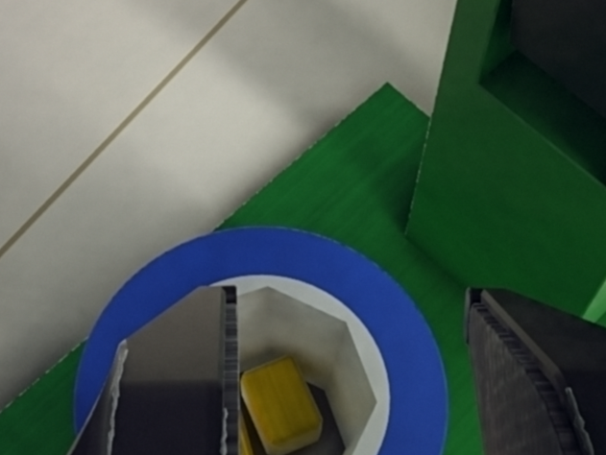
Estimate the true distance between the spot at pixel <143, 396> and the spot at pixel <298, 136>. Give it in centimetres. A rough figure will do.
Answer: 16
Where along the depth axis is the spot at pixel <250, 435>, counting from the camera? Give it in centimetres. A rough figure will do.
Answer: 16
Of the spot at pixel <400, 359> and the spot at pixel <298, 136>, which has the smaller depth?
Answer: spot at pixel <400, 359>
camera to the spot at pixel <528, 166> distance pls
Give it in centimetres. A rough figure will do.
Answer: 16
